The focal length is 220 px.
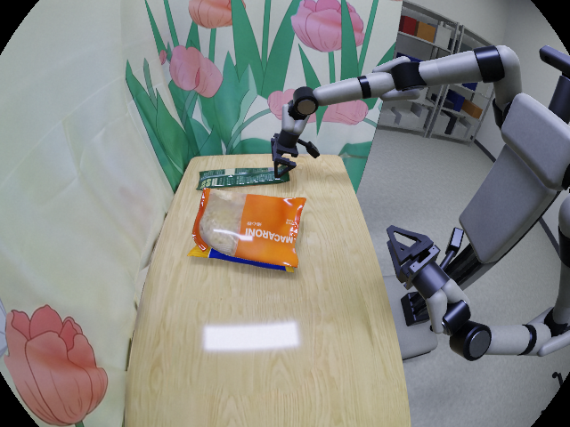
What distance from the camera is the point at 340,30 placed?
51.5 cm

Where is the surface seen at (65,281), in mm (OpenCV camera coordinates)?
(-350, 109, 223)

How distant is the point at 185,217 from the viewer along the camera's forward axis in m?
0.618

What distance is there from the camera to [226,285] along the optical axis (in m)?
0.487

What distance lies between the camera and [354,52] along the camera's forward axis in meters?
0.562

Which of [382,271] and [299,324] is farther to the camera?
[382,271]

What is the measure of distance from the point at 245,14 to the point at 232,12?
0.142 ft

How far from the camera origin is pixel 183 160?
2.646 ft

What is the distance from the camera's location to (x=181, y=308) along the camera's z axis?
1.438 feet

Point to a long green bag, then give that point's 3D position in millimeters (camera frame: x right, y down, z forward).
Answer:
(215,179), at (-229, -113, 708)

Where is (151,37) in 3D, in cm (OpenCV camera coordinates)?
(-38.0, -50.1, 42.0)

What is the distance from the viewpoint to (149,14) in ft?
1.195

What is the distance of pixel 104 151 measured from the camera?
357 mm

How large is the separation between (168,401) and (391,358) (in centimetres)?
47.0

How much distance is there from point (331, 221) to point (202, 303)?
403 mm

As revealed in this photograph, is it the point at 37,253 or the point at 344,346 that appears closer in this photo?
the point at 37,253

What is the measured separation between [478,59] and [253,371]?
2.657 feet
